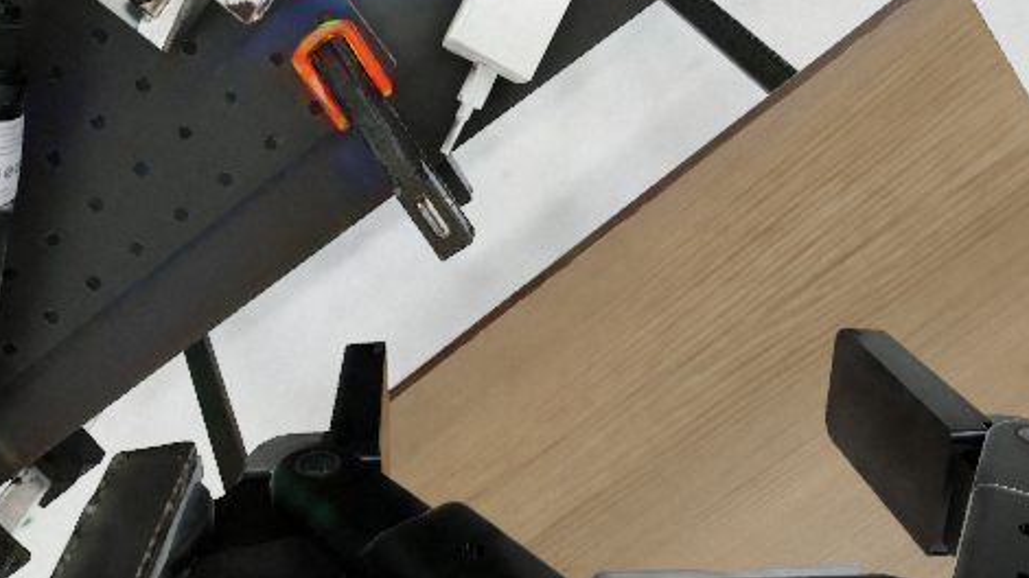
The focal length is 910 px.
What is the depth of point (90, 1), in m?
0.367
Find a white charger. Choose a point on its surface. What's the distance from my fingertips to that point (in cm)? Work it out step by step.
Where the fingertips would meet: at (599, 359), depth ≈ 17.3 cm
White charger: at (489, 20), depth ≈ 36.1 cm
Ahead = object depth - fingertip depth = 36.1 - 17.3 = 18.8 cm
Right of the fingertips ≈ -1.6 cm
Down from the fingertips ≈ -11.0 cm
Distance = √(ahead² + right² + down²) = √(18.8² + (-1.6)² + (-11.0)²) = 21.8 cm
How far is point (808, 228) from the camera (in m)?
0.434
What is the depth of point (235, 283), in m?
0.416
